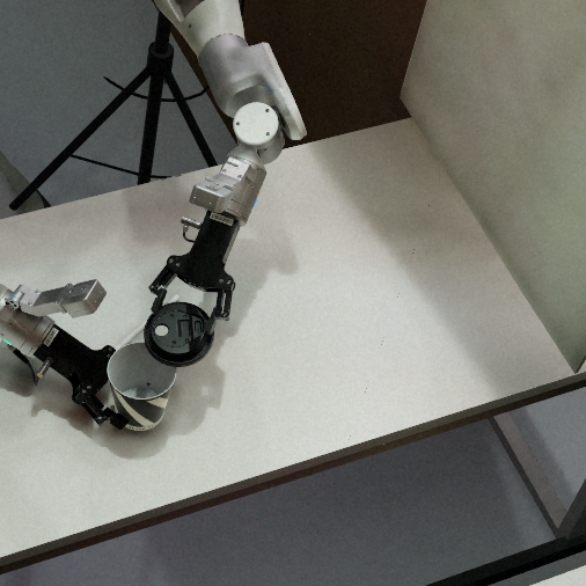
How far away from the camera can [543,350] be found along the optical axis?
257.5cm

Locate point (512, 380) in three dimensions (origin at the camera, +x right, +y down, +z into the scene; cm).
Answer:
(30.4, 12.1, 253.6)

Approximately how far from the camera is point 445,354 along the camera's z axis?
100.19 inches

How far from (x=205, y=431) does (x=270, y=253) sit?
31.7 cm

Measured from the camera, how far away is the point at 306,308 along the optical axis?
2556 mm

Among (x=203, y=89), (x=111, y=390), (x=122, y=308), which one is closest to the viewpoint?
(x=111, y=390)

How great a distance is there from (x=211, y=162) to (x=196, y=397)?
0.86 m

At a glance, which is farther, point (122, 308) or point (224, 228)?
point (122, 308)

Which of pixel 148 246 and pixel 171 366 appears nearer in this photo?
pixel 171 366

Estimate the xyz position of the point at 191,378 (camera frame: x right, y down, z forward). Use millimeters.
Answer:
(-136, 114, 2459)

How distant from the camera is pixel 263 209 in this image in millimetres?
2649

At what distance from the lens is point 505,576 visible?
309.3cm

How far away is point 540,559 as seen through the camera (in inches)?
122.14

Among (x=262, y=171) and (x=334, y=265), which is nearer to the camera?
(x=262, y=171)

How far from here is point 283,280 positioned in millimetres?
2578

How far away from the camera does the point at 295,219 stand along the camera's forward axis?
2.65m

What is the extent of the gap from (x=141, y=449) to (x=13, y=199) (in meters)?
1.04

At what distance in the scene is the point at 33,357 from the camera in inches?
96.08

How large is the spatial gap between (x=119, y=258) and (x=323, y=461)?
41.0 cm

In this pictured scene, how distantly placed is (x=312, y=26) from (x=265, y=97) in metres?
0.75

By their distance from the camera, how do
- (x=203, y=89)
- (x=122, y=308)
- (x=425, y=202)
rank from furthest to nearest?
(x=203, y=89)
(x=425, y=202)
(x=122, y=308)

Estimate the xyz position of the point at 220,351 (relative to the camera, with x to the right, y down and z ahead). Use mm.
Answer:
(-98, 79, 2491)

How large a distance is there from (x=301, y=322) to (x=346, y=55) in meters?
0.67
